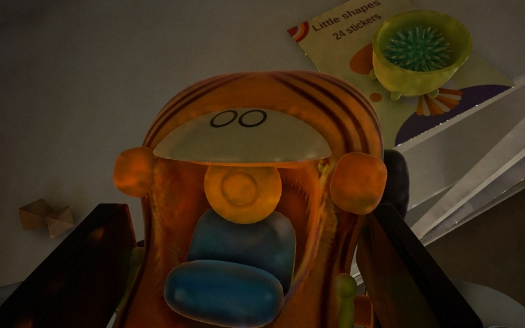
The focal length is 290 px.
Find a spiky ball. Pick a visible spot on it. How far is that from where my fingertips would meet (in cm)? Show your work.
Where the fingertips would meet: pixel (248, 218), depth ≈ 8.9 cm
Spiky ball: pixel (408, 55), depth ≈ 19.8 cm
Ahead = object depth - fingertip depth = 19.8 - 8.9 = 10.9 cm
Right of the fingertips ≈ 10.3 cm
Down from the fingertips ≈ -9.1 cm
Total distance = √(ahead² + right² + down²) = √(10.9² + 10.3² + (-9.1)²) = 17.5 cm
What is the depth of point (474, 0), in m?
0.24
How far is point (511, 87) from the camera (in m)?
0.20
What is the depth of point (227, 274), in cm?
6.6
